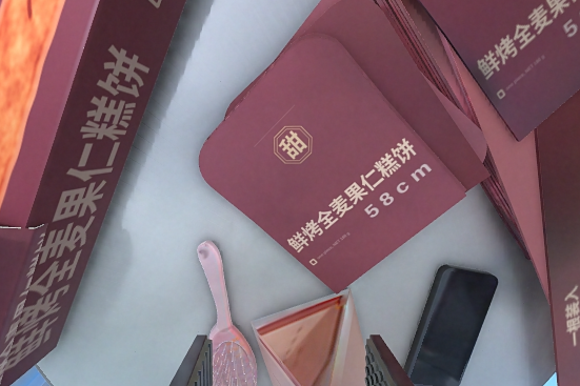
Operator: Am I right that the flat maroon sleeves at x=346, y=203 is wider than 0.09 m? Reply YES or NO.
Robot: YES
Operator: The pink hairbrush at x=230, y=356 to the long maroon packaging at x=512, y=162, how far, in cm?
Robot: 32.0 cm
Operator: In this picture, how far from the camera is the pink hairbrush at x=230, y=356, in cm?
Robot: 21.3 cm
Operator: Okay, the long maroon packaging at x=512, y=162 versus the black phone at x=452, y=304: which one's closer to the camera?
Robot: the long maroon packaging
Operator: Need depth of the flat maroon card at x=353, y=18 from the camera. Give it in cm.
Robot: 16.5 cm
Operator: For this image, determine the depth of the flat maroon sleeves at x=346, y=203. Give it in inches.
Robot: 7.8 in
